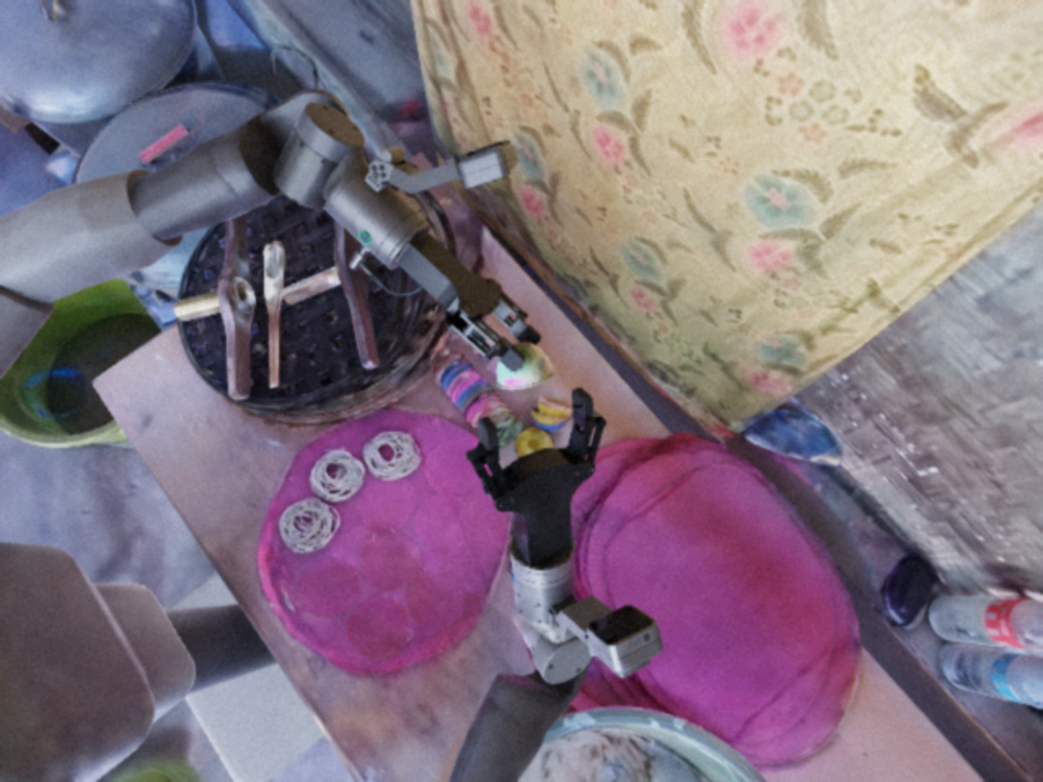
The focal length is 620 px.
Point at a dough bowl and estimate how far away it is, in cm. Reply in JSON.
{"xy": [680, 737], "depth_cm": 73.2}
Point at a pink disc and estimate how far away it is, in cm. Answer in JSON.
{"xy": [400, 608], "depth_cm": 88.2}
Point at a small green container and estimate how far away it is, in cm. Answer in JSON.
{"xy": [525, 373], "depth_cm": 58.2}
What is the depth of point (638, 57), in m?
0.596
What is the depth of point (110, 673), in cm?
62.9
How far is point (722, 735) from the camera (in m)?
0.833
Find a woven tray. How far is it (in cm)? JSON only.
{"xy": [437, 315], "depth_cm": 90.7}
